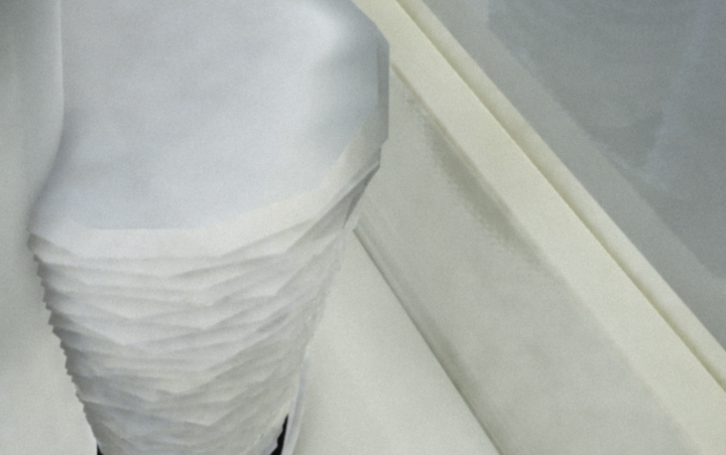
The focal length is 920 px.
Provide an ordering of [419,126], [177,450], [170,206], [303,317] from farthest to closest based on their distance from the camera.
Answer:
[419,126]
[177,450]
[303,317]
[170,206]

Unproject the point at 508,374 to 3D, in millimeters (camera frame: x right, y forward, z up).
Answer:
(45, 291, -46)

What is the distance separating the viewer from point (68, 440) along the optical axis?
224 mm

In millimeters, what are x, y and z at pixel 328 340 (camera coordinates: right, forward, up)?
(-12, 335, -41)

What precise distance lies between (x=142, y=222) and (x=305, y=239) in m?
0.031

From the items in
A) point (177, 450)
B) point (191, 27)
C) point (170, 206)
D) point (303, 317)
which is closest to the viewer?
point (170, 206)

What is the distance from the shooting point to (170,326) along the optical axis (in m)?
0.172

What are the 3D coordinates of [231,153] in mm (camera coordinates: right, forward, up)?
(-23, 157, 13)

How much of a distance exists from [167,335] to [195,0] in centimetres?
6.6

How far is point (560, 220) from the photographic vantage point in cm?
26.0

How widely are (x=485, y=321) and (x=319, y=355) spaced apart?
68mm

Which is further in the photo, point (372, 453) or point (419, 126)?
point (372, 453)

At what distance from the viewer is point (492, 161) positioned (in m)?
0.270

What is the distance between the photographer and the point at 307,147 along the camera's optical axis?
0.159m

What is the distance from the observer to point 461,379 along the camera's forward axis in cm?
32.3

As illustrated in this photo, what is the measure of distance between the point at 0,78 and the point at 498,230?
0.174 meters

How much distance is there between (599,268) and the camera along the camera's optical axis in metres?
0.251

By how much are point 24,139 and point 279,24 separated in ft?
0.206

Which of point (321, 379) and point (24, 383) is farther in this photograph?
point (321, 379)

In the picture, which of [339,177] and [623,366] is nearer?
[339,177]

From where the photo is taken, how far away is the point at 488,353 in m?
0.298

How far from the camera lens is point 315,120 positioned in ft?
0.536

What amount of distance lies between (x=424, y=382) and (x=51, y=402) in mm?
159
